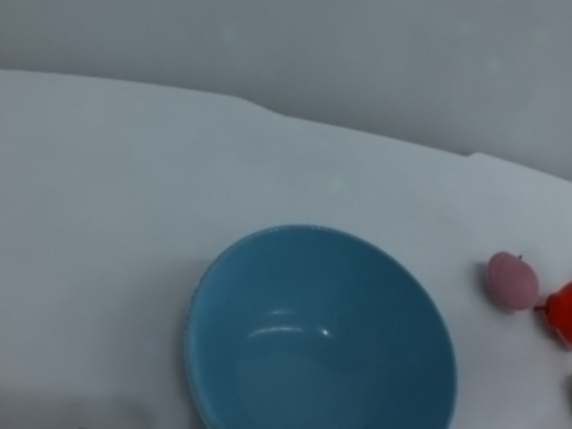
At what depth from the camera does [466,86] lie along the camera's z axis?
20.19 inches

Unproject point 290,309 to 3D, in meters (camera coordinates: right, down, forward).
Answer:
(0.004, 0.061, 0.246)

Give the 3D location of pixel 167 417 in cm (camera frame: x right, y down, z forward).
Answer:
(-6.0, 11.4, 18.8)

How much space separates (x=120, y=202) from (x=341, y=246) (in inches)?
6.61

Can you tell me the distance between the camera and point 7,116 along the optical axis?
0.29 metres

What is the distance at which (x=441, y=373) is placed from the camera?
0.650 feet

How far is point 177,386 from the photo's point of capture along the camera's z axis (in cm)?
20.2

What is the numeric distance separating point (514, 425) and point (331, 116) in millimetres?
421

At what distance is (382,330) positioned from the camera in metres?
0.24

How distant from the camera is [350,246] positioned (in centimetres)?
23.6

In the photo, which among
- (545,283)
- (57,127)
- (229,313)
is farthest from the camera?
(545,283)

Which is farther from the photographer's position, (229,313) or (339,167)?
(339,167)

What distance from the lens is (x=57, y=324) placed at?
19.5cm

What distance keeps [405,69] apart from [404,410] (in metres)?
0.42

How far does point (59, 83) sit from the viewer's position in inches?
13.88

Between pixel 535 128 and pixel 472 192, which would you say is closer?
pixel 472 192

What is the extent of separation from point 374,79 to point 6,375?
495mm
